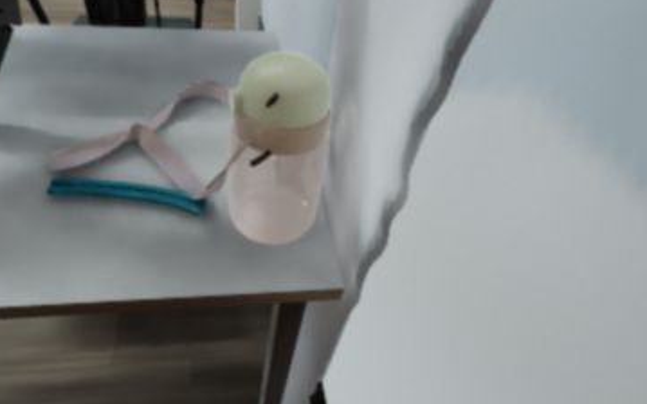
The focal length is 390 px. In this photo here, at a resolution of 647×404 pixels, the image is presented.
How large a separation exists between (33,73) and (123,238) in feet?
1.27

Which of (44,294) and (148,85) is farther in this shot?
(148,85)

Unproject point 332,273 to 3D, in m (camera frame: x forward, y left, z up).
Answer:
(0.389, -0.006, -0.069)

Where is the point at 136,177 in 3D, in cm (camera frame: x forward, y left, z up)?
(43.3, 22.0, 2.8)

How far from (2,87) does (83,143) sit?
20.1 centimetres

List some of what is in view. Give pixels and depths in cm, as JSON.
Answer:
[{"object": "pale pink strap", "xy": [182, 179], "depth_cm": 43.6}, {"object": "teal blue strip", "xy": [136, 193], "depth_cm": 40.1}, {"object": "translucent pale pink bottle", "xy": [276, 174], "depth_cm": 32.6}]

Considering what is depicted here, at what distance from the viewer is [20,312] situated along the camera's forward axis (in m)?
0.31

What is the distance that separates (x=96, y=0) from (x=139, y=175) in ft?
2.46

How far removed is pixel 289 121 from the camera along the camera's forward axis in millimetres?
300

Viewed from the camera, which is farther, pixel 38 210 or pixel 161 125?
pixel 161 125

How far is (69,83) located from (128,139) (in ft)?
0.60

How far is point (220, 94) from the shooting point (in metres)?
0.57

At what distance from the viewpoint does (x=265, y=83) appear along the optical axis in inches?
11.43

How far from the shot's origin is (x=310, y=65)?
308 millimetres

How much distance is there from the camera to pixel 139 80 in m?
0.58

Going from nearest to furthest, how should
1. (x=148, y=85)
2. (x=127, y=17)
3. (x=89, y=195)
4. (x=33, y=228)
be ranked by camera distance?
(x=33, y=228) → (x=89, y=195) → (x=148, y=85) → (x=127, y=17)

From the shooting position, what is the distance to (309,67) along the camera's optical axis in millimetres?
305

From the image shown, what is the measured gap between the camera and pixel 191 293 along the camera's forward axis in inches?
13.60
